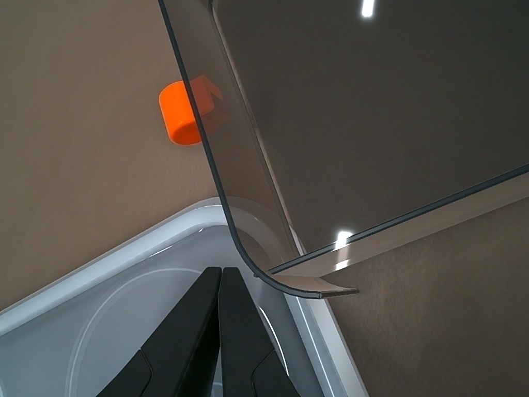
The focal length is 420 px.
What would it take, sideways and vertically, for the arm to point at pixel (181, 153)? 0.8 inches left, 0.4 inches up.
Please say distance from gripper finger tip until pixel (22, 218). Approximately 4.9 inches.
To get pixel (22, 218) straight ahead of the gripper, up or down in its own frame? Down.
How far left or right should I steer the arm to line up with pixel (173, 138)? 0.6 inches left.
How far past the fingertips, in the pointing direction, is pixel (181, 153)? Approximately 2.4 inches.
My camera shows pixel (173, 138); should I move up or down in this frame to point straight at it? Up.
